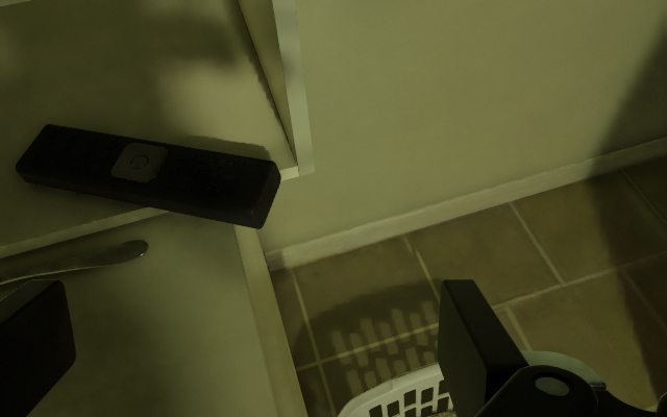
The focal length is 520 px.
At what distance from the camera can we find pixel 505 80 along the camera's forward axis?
1.016 m

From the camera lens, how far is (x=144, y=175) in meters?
0.377

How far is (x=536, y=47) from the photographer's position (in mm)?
969

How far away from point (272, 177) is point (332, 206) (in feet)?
2.611

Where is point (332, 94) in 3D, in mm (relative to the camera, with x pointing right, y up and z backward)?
(-1, 200, -910)

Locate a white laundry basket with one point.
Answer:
[378,395]

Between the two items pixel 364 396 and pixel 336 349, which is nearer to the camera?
pixel 364 396

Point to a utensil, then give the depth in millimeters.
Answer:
[129, 251], 382 millimeters

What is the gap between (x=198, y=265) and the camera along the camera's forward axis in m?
0.376

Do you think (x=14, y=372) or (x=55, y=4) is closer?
(x=14, y=372)

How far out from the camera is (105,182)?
0.378 m

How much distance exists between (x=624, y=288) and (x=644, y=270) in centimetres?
7.5

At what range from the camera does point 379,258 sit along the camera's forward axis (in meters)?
1.292

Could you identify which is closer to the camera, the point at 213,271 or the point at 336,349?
the point at 213,271

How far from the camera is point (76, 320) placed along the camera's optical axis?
35.6 cm

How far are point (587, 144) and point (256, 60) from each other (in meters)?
1.068

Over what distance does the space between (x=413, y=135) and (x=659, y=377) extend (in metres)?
0.729

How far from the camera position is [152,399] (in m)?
0.323

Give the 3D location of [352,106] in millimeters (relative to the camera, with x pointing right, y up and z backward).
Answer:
(35, 185, -948)
